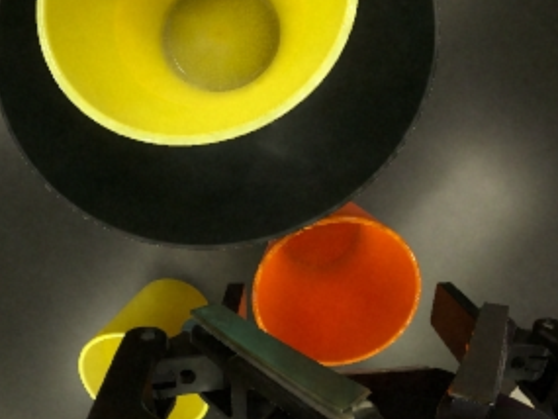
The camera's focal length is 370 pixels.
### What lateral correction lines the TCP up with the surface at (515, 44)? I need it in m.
Around 0.133 m right.

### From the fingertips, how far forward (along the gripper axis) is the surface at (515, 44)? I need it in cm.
It's 6.0 cm.

